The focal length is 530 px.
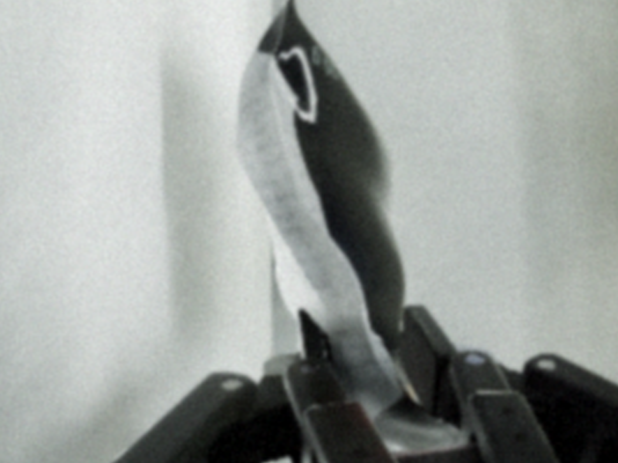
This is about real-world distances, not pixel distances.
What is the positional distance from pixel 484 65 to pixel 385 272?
31.2cm

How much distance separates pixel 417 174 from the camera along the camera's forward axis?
1.273 feet

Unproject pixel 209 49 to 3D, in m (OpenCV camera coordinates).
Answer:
(-0.046, -0.087, 0.239)

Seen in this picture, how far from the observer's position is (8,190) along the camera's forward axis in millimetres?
95

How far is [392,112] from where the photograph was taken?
0.39m

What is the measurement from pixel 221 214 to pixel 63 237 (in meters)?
0.14

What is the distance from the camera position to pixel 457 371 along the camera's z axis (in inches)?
4.80

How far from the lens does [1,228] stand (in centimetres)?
9.3

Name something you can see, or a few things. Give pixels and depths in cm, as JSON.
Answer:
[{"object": "black chip bag", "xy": [309, 137], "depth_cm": 15.1}]

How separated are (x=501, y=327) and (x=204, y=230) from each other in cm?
24.6

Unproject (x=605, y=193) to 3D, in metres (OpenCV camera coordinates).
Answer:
(0.231, -0.034, 0.371)

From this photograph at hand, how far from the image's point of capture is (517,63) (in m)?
0.39

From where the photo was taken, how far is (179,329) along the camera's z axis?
0.637ft

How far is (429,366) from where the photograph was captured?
14.0 centimetres

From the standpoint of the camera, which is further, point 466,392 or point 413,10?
point 413,10

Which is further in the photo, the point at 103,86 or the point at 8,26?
the point at 103,86

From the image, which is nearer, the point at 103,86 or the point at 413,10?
the point at 103,86

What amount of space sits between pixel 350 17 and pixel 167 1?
0.25m
